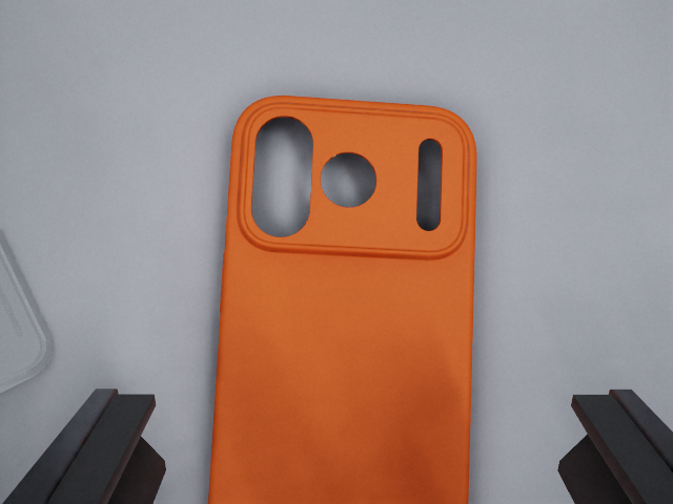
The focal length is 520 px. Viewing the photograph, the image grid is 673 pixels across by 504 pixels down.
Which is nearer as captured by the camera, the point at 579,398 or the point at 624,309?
the point at 579,398

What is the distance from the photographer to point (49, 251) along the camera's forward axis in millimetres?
161

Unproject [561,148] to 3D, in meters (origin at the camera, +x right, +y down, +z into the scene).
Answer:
(0.075, -0.035, 0.174)

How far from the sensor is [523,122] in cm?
17.4

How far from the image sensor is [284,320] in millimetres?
152

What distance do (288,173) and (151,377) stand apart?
7.6 cm

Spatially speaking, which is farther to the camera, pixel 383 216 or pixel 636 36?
pixel 636 36

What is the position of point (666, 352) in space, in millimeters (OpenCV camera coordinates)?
(108, 33, 171)

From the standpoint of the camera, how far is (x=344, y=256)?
0.506 feet

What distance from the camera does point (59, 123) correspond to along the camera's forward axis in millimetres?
164

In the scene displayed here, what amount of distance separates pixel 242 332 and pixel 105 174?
67 millimetres

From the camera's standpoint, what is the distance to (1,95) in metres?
0.163

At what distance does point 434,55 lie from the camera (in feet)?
0.571

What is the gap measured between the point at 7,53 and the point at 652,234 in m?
0.217

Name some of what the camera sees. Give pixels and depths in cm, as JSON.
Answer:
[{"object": "orange phone case", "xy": [359, 303], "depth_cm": 15.4}]

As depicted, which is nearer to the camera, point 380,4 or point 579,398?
point 579,398

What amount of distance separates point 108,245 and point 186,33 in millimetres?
73

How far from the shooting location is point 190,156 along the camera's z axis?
166mm
